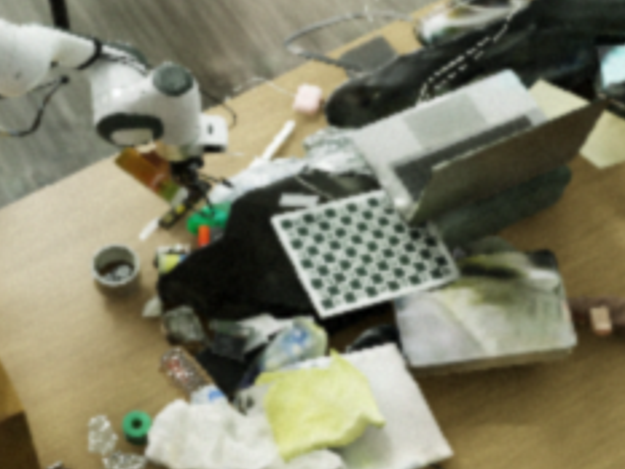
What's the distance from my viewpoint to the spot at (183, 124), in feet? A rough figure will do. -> 9
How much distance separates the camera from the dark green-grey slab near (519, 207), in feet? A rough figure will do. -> 9
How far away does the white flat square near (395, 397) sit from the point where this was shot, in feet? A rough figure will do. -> 9
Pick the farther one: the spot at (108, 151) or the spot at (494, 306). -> spot at (108, 151)
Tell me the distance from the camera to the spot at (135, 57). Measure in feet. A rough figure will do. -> 9
